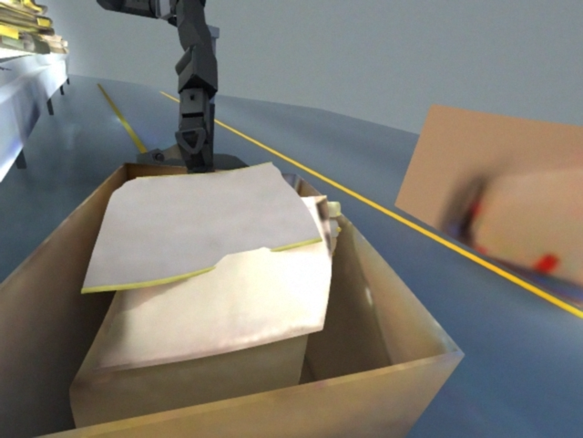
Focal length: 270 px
Q: I'd like the distance from the camera to the point at 388,283.
Options: 45.6 cm | 22.1 cm
A: 45.6 cm
Q: What distance is the point at 2,404 from the camera at?
Options: 62.0 cm | 28.2 cm
A: 28.2 cm
Q: Along the viewing direction, how far away is the point at 33,47?
Options: 157.2 cm | 241.3 cm | 370.3 cm | 102.5 cm
A: 102.5 cm
Q: How far away does the point at 98,239 sit from the point where this was shot?
Options: 23.8 cm | 41.5 cm
A: 41.5 cm
Q: the point at 43,6 further than 60 cm from cam
Options: No | Yes
A: Yes
